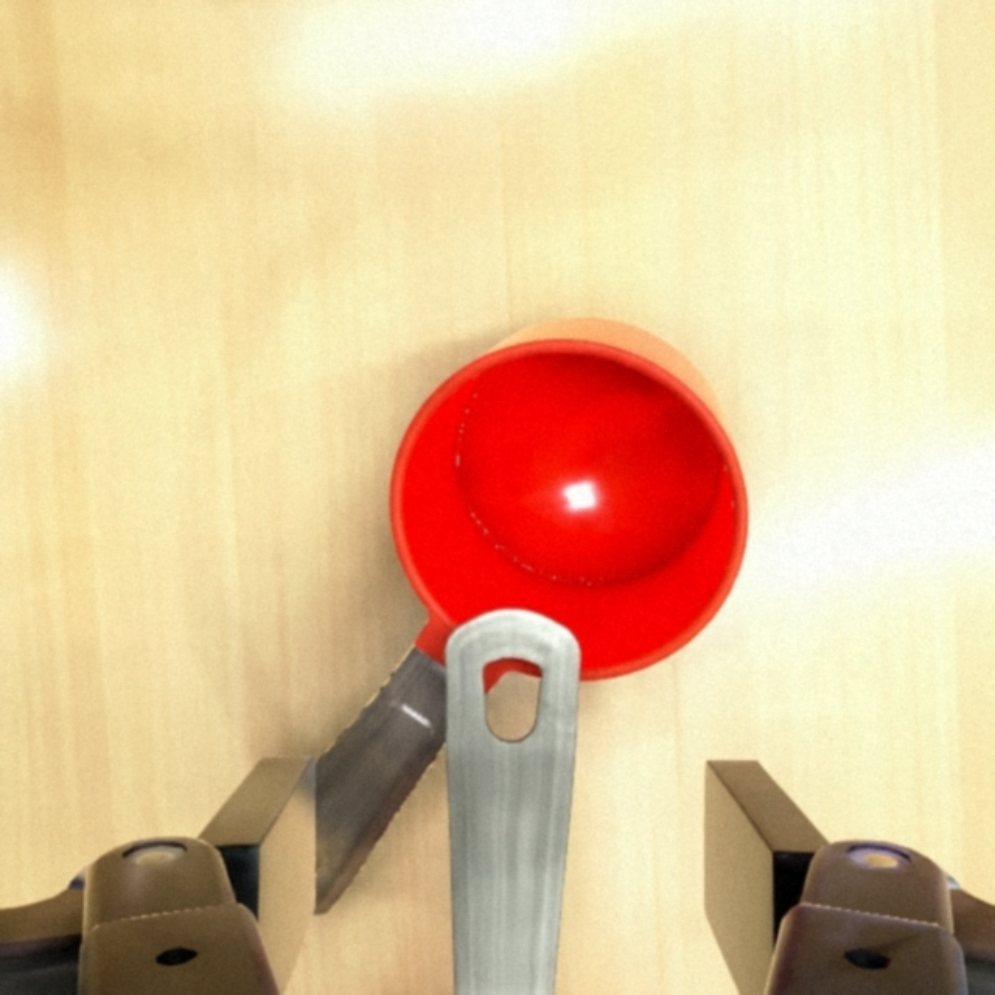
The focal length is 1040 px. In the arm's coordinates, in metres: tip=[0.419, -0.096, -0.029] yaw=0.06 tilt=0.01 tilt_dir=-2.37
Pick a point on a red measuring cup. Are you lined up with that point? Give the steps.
Red measuring cup: at (490, 854)
Spot straight below the gripper: (509, 802)
Offset right in the image ≈ -0.002 m
Offset up in the image ≈ -0.007 m
Image right, in the arm's axes = (cos(yaw), sin(yaw)) = (cos(0.06), sin(0.06)) = (0.998, 0.060)
Image up, in the arm's axes = (-sin(yaw), cos(yaw)) = (-0.060, 0.998)
Move = offset right × image right + offset up × image up = -0.002 × (0.998, 0.060) + (-0.007) × (-0.060, 0.998) = (-0.002, -0.007) m
Target = tip + move = (0.419, -0.096) + (-0.002, -0.007) = (0.417, -0.103) m
Distance to move = √((-0.002)² + (-0.007)²) = 0.007 m
Lined up (within 0.02 m)? 0.007 < 0.02, so yes
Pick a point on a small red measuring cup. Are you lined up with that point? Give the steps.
Small red measuring cup: at (523, 512)
Spot straight below the gripper: (509, 802)
Offset right in the image ≈ 0.002 m
Offset up in the image ≈ 0.041 m
Image right, in the arm's axes = (cos(yaw), sin(yaw)) = (cos(0.06), sin(0.06)) = (0.998, 0.060)
Image up, in the arm's axes = (-sin(yaw), cos(yaw)) = (-0.060, 0.998)
Move = offset right × image right + offset up × image up = 0.002 × (0.998, 0.060) + 0.041 × (-0.060, 0.998) = (0.000, 0.041) m
Target = tip + move = (0.419, -0.096) + (0.000, 0.041) = (0.419, -0.055) m
Distance to move = √(0.000² + 0.041²) = 0.041 m
Lined up (within 0.02 m)? 0.041 ≥ 0.02, so no
